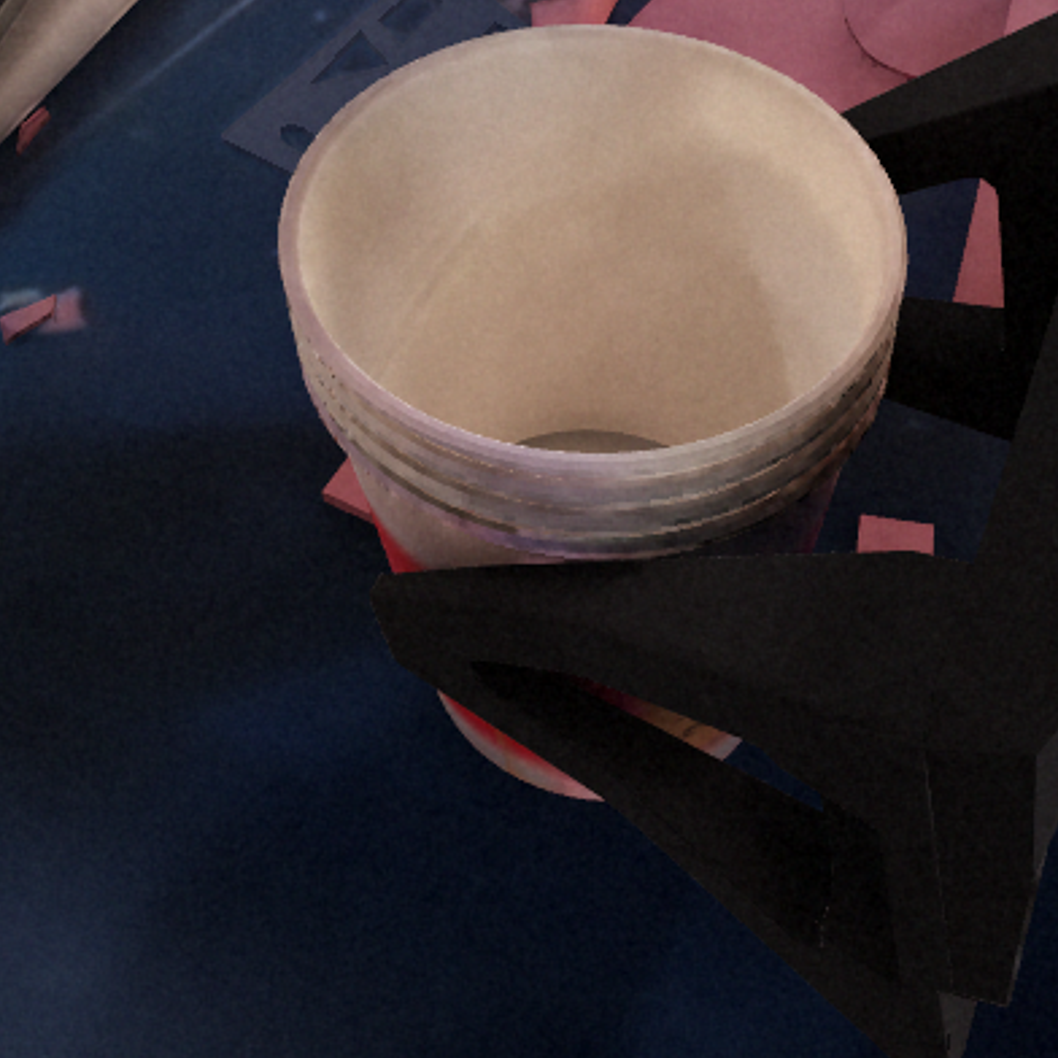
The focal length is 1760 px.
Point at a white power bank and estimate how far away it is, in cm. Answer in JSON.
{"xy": [71, 6], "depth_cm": 42.2}
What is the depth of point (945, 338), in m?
0.25
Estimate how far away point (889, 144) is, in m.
0.23
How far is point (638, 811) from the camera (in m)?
0.21
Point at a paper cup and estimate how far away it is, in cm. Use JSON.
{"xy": [543, 263], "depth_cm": 25.5}
